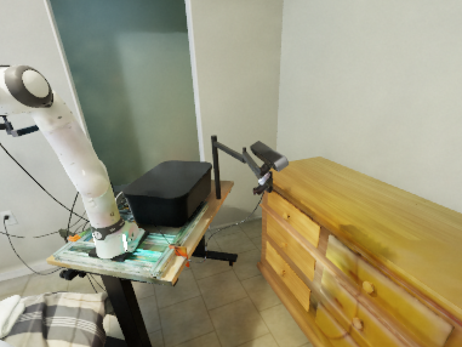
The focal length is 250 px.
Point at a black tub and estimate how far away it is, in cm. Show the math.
Location: (184, 185)
Endpoints: (122, 191), (208, 195)
Span in the image = √((208 − 122)² + (195 − 191)²) = 86 px
Physical span ≈ 48.3 cm
Depth = focal length × physical span ÷ span in the image = 250 × 48.3 ÷ 86 = 140.4 cm
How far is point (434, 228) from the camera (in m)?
0.981
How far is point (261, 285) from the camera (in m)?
1.902
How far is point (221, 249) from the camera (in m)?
2.306
